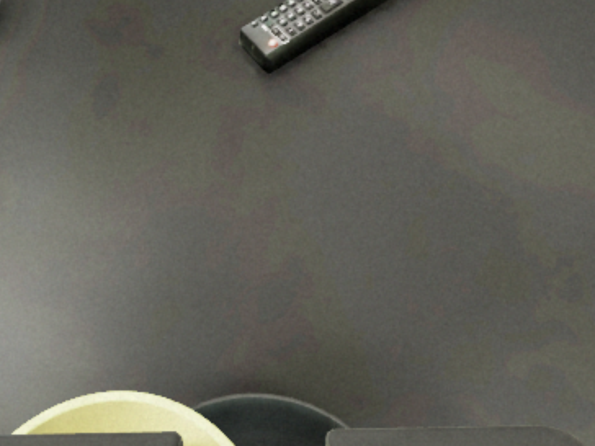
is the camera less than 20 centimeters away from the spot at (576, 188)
no
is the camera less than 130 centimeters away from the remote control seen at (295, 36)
yes
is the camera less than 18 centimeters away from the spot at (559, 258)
no
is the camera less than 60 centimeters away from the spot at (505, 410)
yes
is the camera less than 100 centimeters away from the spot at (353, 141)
yes
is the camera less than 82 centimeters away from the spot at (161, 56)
yes
